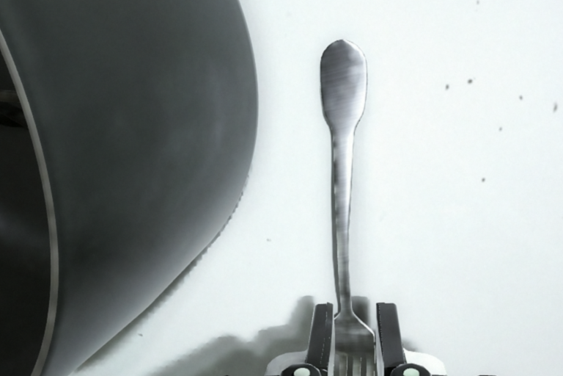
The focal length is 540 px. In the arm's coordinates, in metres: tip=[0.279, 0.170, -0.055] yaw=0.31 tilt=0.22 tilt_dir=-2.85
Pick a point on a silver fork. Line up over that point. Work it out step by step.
Silver fork: pixel (336, 74)
Where the gripper would land: (377, 277)
Gap right in the image ~ -0.016 m
Gap up in the image ~ 0.083 m
Image right, in the arm's axes = (cos(yaw), sin(yaw)) = (cos(0.31), sin(0.31)) = (0.952, 0.305)
Image up, in the arm's axes = (-sin(yaw), cos(yaw)) = (-0.305, 0.952)
Move = gap right * image right + gap up * image up = -0.016 * (0.952, 0.305) + 0.083 * (-0.305, 0.952) = (-0.041, 0.074) m
Target = tip + move = (0.279, 0.170) + (-0.041, 0.074) = (0.238, 0.244) m
Length of the move = sqrt((-0.041)**2 + 0.074**2) = 0.085 m
Lined up before the move (within 0.02 m)? 0.085 >= 0.02, so no
